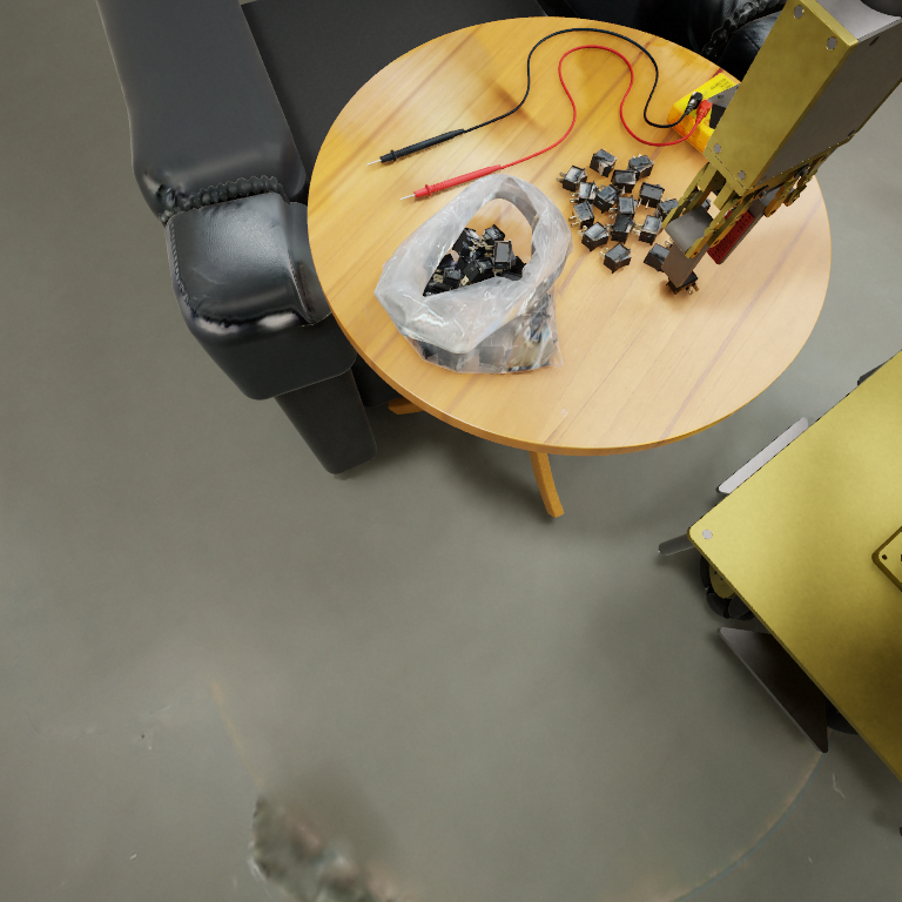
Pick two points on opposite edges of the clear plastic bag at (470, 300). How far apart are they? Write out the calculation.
Actual size ≈ 15.5 cm
Edges: (464, 373), (482, 177)
Apparent size = √((482 − 464)² + (373 − 177)²) = 197 px
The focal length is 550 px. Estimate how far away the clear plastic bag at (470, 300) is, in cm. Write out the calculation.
Distance = focal length × actual size ÷ apparent size = 550 × 15.5 ÷ 197 = 43.3 cm
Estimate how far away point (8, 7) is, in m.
1.341
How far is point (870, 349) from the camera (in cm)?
111.0
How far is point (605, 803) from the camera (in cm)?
85.5
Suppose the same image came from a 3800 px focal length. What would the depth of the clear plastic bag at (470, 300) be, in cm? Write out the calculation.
Distance = focal length × actual size ÷ apparent size = 3800 × 15.5 ÷ 197 = 299.0 cm
